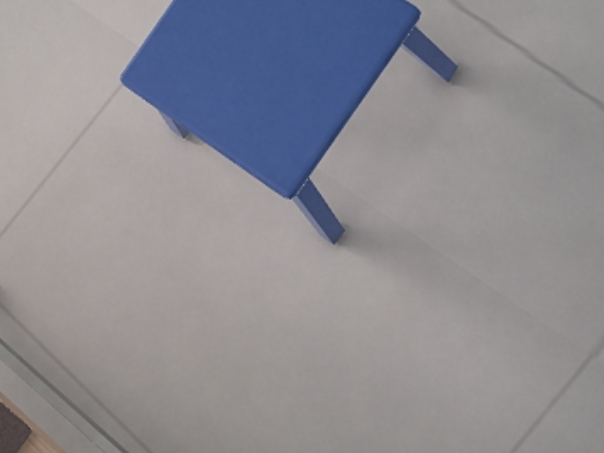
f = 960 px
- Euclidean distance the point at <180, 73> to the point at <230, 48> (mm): 71
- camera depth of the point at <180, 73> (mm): 1189
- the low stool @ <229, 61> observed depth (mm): 1176
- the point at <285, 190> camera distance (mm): 1143
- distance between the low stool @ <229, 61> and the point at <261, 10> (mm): 74
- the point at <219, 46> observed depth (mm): 1182
